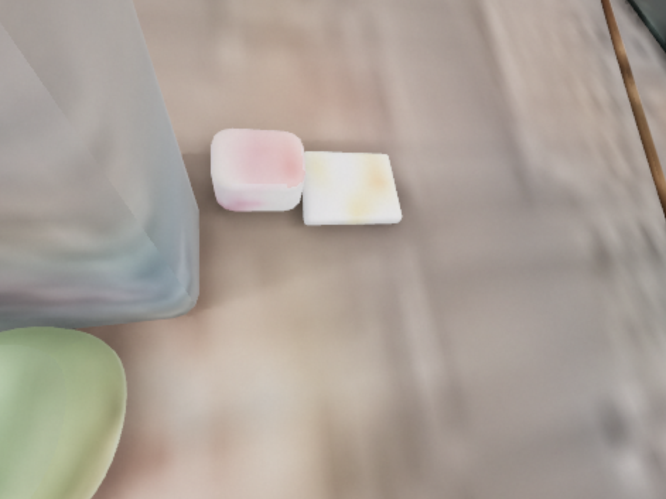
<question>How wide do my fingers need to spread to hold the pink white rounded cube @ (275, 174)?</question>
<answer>approximately 36 millimeters</answer>
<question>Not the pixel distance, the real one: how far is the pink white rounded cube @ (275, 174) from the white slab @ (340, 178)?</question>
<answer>approximately 35 millimeters</answer>
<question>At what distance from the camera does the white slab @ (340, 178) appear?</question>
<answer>approximately 166 millimeters</answer>
